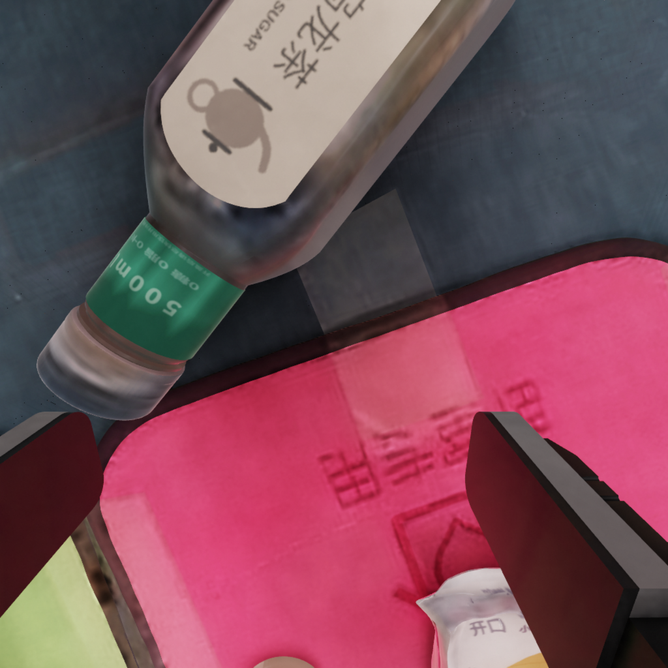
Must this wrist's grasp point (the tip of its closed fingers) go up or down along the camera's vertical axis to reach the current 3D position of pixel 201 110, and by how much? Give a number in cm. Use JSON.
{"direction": "up", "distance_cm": 7.9}

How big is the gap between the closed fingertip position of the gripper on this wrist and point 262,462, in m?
0.082

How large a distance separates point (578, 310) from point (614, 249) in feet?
0.095

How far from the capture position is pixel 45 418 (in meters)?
0.064

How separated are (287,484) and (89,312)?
101 millimetres

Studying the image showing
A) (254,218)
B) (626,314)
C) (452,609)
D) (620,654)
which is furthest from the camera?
(626,314)

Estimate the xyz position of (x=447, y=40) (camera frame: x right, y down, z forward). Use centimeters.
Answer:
(3.0, -7.7, 9.1)

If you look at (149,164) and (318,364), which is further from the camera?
(318,364)

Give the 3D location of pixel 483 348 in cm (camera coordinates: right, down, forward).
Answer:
(6.4, 0.6, 14.7)

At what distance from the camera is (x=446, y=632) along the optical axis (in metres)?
0.121

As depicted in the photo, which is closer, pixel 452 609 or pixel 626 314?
pixel 452 609

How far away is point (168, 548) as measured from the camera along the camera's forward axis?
15.1 centimetres

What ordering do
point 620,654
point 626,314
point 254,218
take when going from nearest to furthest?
point 620,654 → point 254,218 → point 626,314

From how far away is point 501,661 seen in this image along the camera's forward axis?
0.422 feet

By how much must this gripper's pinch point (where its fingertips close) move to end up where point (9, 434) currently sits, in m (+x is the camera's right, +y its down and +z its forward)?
(-0.045, -0.006, -0.017)

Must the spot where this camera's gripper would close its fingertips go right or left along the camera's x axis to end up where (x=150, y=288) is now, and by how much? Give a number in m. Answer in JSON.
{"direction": "left", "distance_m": 0.042}

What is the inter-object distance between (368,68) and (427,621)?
208mm

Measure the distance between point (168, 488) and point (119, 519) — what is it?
2.6cm

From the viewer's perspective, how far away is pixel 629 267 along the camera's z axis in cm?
14.6

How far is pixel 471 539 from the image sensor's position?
152 millimetres

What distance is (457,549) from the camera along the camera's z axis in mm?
152

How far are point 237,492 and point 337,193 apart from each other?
12.8 centimetres

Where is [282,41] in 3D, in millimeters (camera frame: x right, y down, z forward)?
(-13, -73, 86)

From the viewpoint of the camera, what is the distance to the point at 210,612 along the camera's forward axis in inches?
6.03

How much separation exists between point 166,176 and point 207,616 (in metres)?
0.178

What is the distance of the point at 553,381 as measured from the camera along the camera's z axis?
0.485ft

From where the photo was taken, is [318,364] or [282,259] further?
[318,364]
